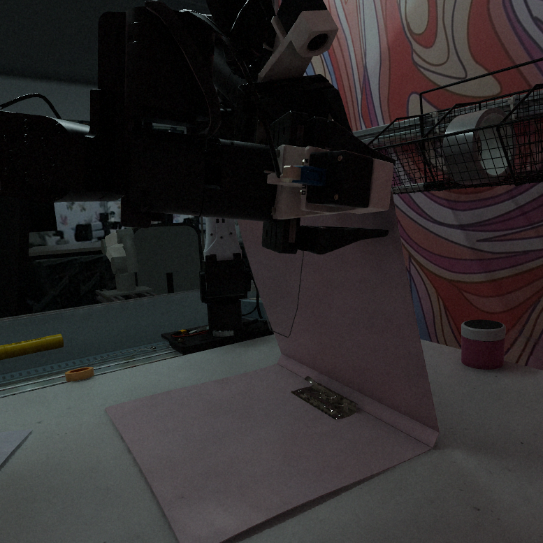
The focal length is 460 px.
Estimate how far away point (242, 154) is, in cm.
32.4
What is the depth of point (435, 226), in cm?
83.7
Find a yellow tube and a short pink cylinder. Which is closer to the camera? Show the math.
Yellow tube: at (57, 339), depth: about 82.8 cm
Short pink cylinder: at (479, 333), depth: about 64.4 cm
Depths: 64.4 < 82.8
Closer: short pink cylinder
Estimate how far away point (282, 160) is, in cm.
31.9
